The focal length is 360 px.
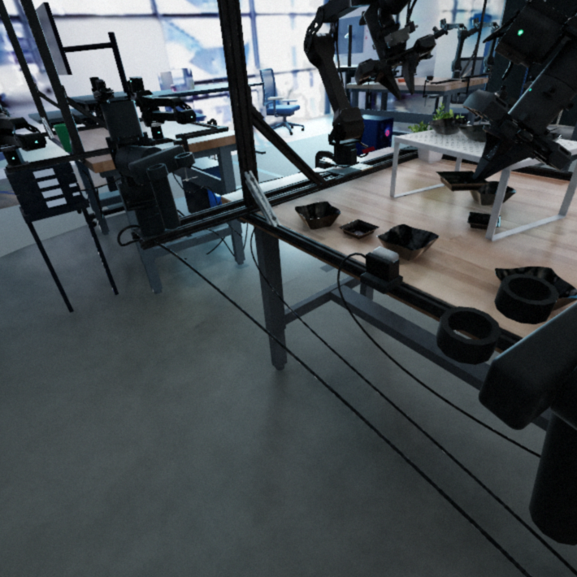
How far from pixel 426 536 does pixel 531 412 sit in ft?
3.391

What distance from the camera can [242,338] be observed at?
167.9 cm

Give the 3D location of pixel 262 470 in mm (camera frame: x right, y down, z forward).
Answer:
(-84, 574, 1151)

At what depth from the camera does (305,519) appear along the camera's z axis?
1025mm

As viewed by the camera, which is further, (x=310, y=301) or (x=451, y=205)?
(x=310, y=301)

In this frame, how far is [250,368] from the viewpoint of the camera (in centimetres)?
151.7

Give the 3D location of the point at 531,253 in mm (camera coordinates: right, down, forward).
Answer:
(450, -65, 669)

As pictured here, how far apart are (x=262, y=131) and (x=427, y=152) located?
2.066 ft

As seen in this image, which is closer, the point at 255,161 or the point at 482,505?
the point at 255,161

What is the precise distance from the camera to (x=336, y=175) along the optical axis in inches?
44.54

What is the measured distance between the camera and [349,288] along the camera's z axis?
59.21 inches

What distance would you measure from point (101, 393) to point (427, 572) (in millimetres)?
1255

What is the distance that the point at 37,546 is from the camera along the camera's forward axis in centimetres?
100.8

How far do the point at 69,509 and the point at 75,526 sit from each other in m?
0.064

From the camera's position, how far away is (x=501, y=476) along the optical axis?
1.092m

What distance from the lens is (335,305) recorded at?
1850 mm

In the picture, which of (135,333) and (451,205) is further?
(135,333)
